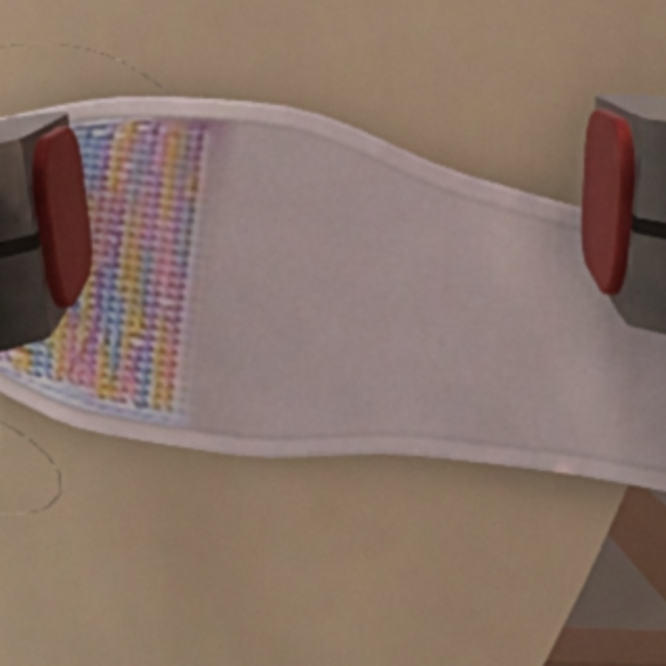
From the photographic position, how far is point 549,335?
158 millimetres

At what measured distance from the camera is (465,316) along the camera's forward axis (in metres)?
0.16

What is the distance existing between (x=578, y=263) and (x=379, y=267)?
0.147 feet

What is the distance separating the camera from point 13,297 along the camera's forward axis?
11.0cm

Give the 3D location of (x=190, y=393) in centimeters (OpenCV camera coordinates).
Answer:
(-3.2, 1.4, 16.3)

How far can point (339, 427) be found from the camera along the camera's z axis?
0.536 feet

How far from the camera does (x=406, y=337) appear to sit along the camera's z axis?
16.0cm

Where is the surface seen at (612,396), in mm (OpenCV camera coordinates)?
(64, 15, 158)

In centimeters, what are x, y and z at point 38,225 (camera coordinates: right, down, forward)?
(-4.8, -1.7, 11.1)

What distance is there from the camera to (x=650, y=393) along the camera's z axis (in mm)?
157

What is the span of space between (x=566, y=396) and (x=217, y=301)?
81mm

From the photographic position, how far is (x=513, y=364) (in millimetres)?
160

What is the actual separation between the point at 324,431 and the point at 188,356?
0.115 ft

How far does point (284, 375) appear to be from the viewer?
16.2 centimetres

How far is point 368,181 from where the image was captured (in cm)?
15.6
